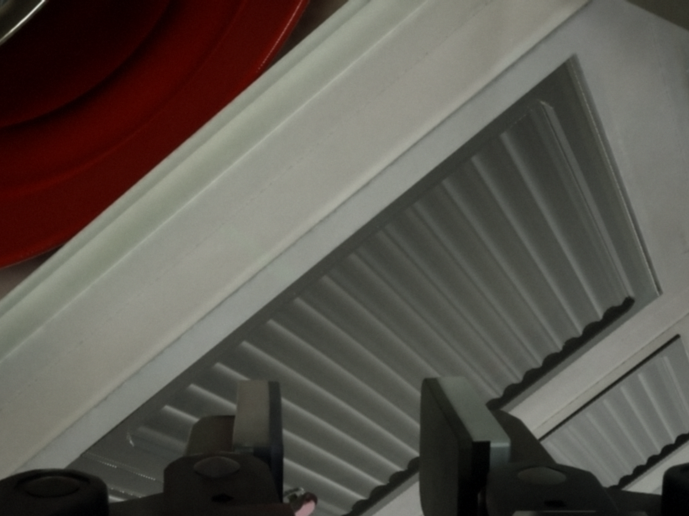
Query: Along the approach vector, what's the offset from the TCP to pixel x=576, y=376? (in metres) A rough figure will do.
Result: 0.33 m
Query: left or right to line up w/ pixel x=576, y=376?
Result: Right
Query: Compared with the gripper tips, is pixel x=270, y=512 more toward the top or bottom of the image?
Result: Bottom
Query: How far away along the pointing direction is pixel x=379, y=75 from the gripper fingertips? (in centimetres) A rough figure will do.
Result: 12 cm
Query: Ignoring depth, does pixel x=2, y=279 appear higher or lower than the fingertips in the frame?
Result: Higher
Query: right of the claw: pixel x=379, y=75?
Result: Yep
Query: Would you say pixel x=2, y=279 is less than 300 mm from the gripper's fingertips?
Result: Yep
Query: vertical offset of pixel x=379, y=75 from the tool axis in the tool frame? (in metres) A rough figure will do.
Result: Up by 0.06 m
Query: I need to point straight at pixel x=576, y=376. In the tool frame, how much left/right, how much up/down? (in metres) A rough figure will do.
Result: Right by 0.13 m and down by 0.08 m
